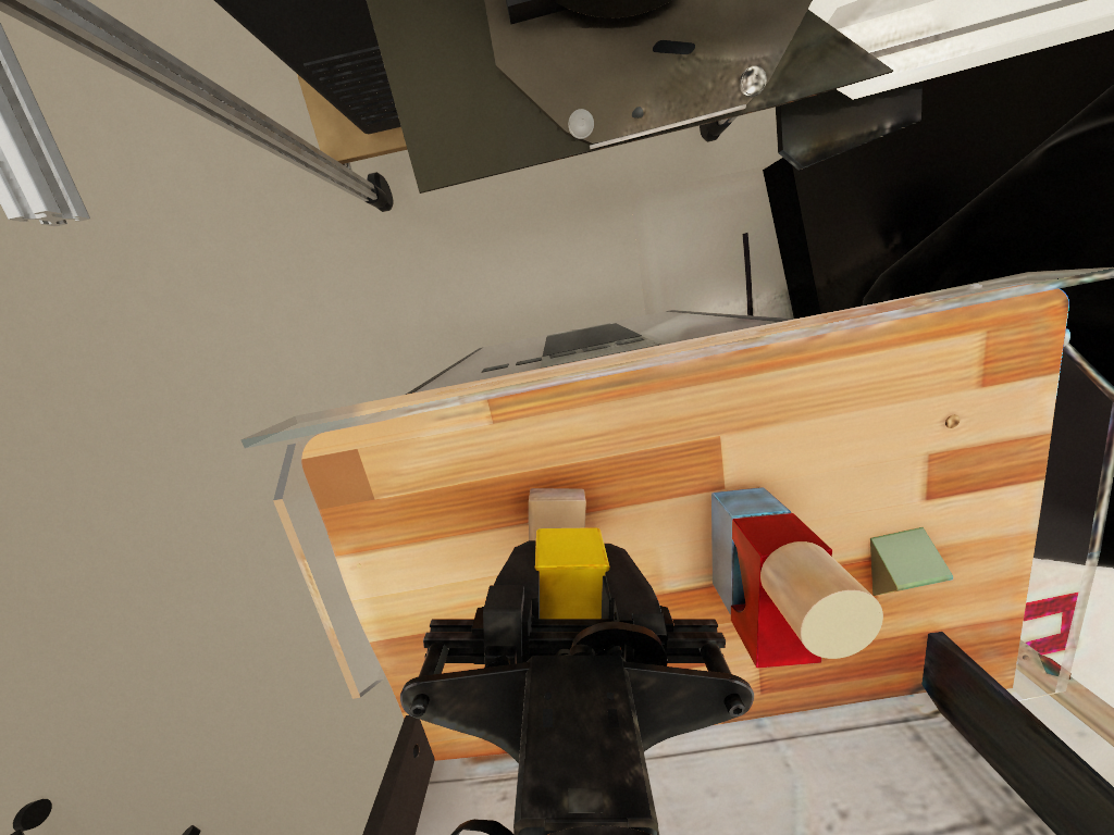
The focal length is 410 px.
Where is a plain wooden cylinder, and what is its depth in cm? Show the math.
Position in the image: (852, 623)
Edges: (791, 627), (847, 571)
Span in pixels = sqrt((847 - 791)**2 + (627 - 571)**2) = 79 px
True span ~ 2.9 cm
Depth = focal length * true span / span in pixels = 410 * 2.9 / 79 = 15.1 cm
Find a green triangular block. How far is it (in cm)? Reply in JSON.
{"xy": [903, 555], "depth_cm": 22.8}
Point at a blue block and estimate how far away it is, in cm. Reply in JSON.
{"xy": [757, 501], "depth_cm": 21.1}
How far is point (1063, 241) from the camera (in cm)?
29.7
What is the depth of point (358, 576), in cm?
24.1
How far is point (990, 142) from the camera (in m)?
0.344
